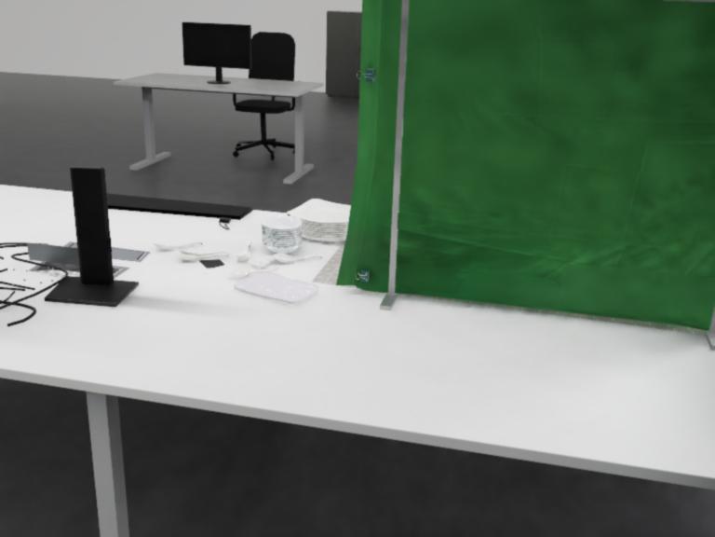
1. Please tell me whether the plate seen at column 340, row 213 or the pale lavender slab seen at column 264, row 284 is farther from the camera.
the plate
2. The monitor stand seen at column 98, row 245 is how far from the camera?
7 feet
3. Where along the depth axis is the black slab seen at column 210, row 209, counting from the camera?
10 feet
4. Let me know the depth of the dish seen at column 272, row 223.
8 feet
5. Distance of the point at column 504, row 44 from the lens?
6 feet
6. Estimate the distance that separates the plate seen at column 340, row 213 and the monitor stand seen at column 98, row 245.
3 feet
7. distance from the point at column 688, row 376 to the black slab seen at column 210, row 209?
6 feet
